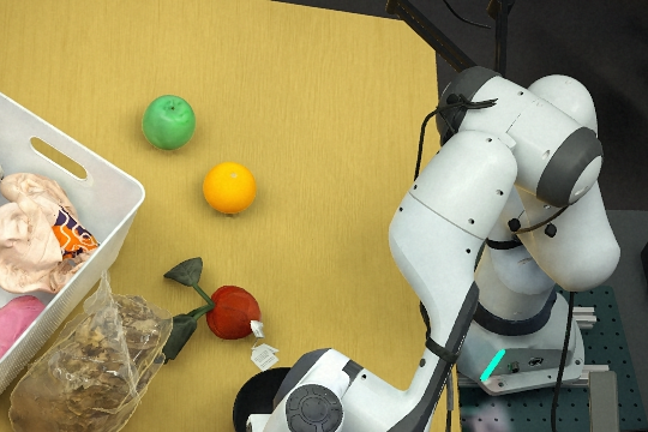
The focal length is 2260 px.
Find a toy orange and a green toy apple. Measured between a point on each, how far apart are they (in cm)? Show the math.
Toy orange: pixel (219, 189), depth: about 326.5 cm
Green toy apple: pixel (167, 125), depth: about 329.6 cm
Offset across the image: about 12.0 cm
Depth offset = 329.6 - 326.5 = 3.1 cm
Distance = sqrt(offset across the image^2 + depth offset^2) = sqrt(12.0^2 + 3.1^2) = 12.4 cm
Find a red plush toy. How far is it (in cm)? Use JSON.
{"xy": [237, 305], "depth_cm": 313.1}
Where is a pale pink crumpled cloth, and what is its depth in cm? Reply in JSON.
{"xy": [49, 222], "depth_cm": 311.3}
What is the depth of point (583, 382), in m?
3.399
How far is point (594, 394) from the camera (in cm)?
268.5
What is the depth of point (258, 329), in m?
3.138
